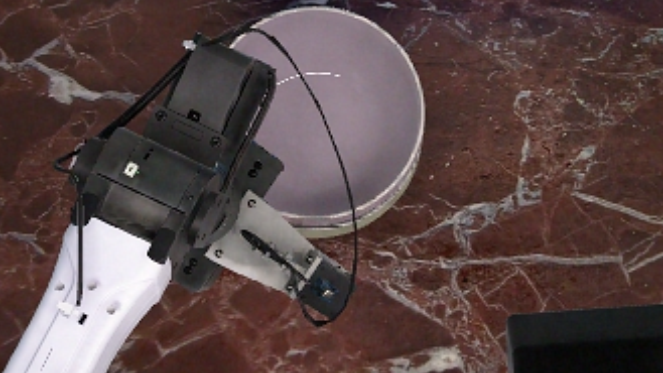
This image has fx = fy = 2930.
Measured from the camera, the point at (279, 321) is 2.11 m away.
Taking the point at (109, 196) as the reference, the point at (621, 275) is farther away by 0.41 m.
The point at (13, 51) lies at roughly 2.17 m from the camera.
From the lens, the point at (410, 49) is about 2.17 m away.
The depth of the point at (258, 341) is 2.11 m.
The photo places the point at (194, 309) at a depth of 2.11 m.
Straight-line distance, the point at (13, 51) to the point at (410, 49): 0.29 m.
